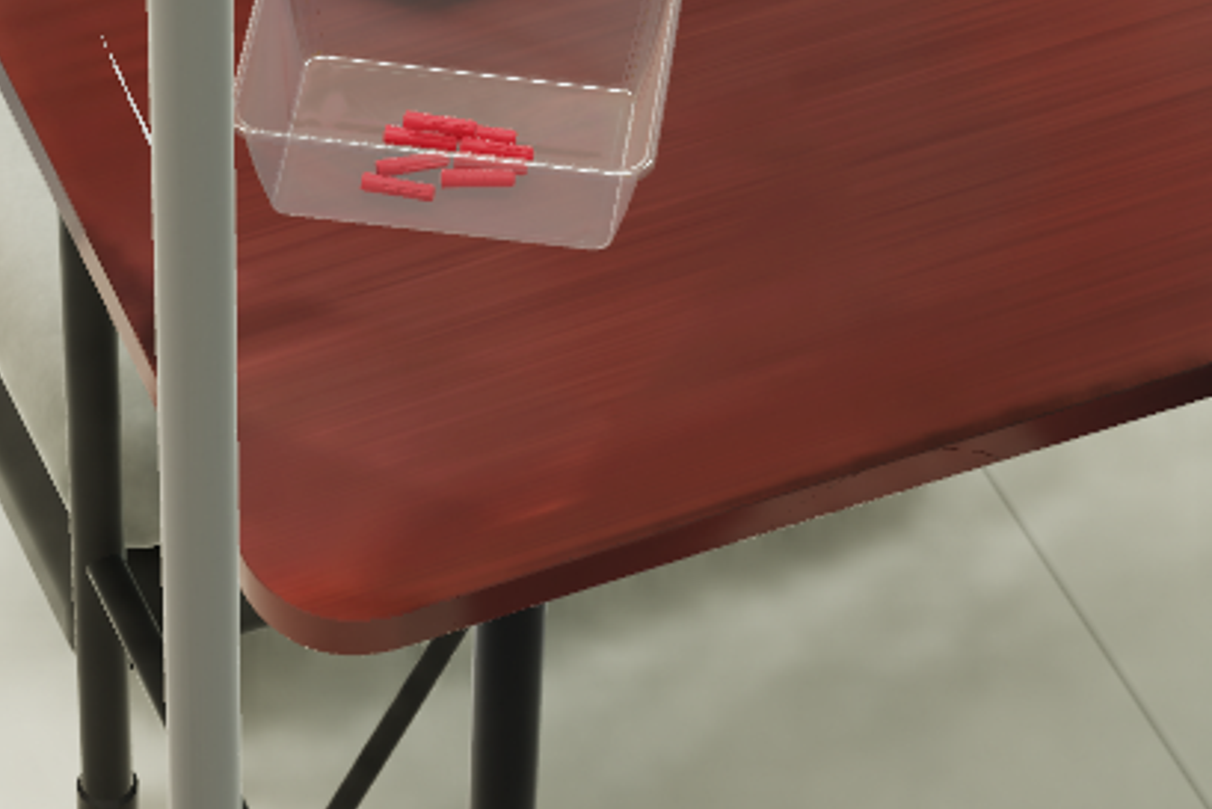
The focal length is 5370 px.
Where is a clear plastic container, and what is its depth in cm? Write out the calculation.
Position in the image: (342, 25)
Edges: (240, 61), (663, 109)
Apparent size = sqrt((663 - 240)**2 + (109 - 61)**2) = 426 px
True size ~ 14.4 cm
Depth = focal length * true size / apparent size = 5370 * 14.4 / 426 = 181.5 cm
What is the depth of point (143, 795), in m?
2.582
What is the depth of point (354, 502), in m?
1.732
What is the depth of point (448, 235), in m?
1.821
